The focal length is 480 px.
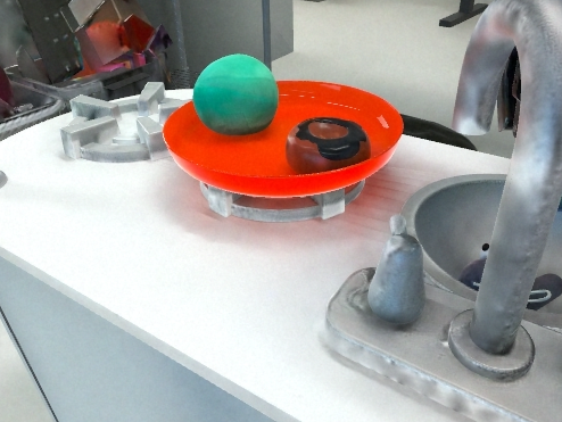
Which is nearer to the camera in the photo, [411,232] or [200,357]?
[200,357]

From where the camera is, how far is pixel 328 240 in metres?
0.314

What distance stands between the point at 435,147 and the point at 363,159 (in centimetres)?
13.6

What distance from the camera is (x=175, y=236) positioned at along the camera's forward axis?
324 millimetres

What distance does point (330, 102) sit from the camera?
17.13 inches

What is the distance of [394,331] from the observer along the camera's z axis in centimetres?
22.9

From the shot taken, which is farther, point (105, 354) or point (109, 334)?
point (105, 354)

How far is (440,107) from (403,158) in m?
1.375

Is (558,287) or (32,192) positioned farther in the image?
(32,192)

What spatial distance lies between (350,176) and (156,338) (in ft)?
0.497

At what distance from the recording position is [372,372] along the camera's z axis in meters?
0.228

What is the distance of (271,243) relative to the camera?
0.313 metres

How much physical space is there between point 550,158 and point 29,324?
1.324 feet

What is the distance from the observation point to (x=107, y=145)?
0.423m

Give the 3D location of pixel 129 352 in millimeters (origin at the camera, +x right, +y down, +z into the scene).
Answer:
(-96, 89, 307)

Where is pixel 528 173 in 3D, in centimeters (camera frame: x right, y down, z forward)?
(8.4, -1.3, 16.0)

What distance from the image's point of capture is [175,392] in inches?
11.67

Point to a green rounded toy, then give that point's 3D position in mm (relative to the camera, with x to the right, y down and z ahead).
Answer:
[249, 101], at (-23, -82, 359)
